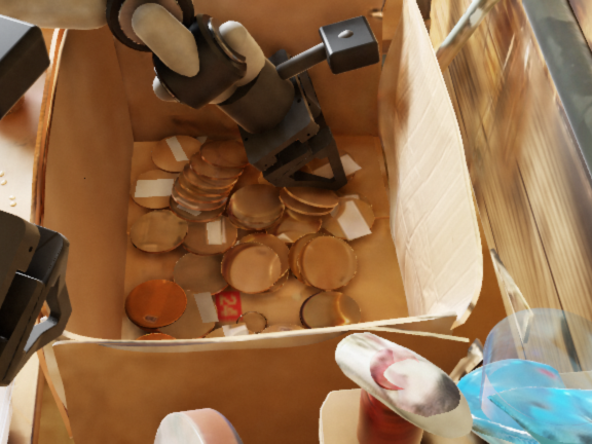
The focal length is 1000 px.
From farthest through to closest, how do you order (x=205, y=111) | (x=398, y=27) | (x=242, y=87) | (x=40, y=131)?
(x=205, y=111) → (x=398, y=27) → (x=242, y=87) → (x=40, y=131)

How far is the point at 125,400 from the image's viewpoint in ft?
1.957

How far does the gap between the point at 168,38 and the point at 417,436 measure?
0.374 m

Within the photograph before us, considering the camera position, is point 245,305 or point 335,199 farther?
point 335,199

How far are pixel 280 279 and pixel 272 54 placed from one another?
0.656ft

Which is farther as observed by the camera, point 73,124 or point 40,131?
point 73,124

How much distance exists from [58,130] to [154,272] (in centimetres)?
17.4

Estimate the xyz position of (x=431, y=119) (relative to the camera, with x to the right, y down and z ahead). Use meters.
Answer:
(0.102, -0.077, 0.753)

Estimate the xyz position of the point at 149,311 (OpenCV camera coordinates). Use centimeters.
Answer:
(-11.8, 7.2, 80.9)

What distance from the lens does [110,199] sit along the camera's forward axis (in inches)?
32.98

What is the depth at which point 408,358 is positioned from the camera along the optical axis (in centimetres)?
45.2

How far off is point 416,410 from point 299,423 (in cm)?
19.6

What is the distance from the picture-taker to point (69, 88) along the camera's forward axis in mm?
767

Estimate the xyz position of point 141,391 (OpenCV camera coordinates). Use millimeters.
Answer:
(-91, 100, 593)

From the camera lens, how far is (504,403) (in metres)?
0.447

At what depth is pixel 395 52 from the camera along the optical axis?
0.859 metres

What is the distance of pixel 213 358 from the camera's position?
58.0 centimetres

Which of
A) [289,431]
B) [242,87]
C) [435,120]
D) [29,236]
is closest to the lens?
[29,236]

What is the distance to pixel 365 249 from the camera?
0.866 metres

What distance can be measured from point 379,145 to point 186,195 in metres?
0.198

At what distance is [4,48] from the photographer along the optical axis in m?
0.407

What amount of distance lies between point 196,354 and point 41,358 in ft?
0.348

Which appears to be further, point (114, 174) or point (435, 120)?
point (114, 174)
